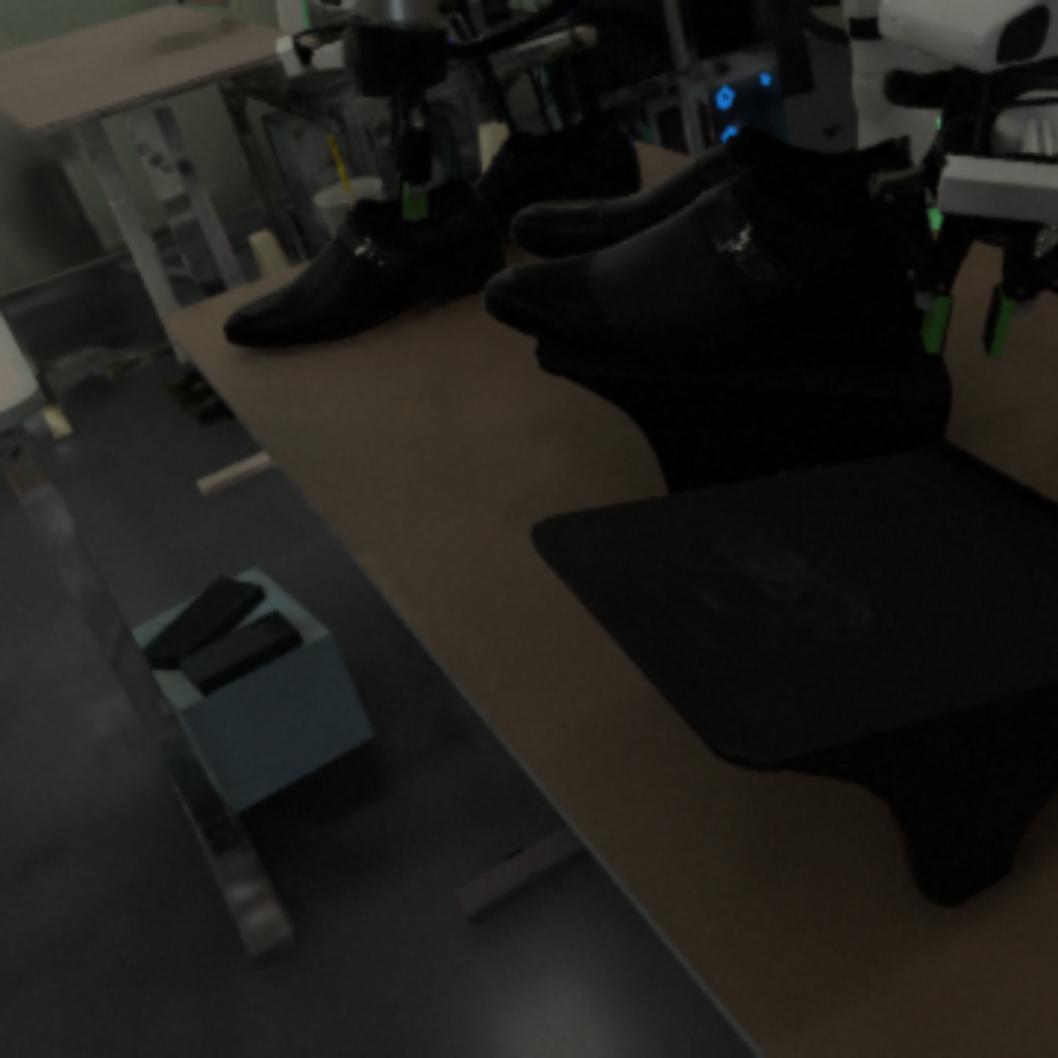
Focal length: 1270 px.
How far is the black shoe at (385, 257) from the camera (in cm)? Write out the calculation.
True size ≈ 26.1 cm
Opposite edges: (235, 310), (496, 218)
Size in the image = √((496 - 235)² + (310 - 218)²) = 277 px
Depth = focal length · true size / size in the image = 1270 · 26.1 / 277 = 119.7 cm
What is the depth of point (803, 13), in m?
1.476
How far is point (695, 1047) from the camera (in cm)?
149.7
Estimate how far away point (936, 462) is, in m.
0.688
